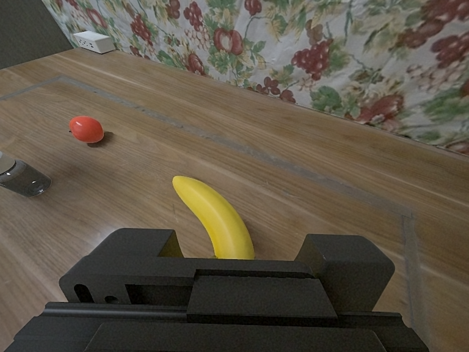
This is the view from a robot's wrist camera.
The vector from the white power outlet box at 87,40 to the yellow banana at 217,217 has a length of 95.7 centimeters.
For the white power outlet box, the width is 8.0 centimeters.
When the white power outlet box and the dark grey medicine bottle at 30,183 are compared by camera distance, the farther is the white power outlet box.
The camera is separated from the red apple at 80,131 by 32.6 centimeters.
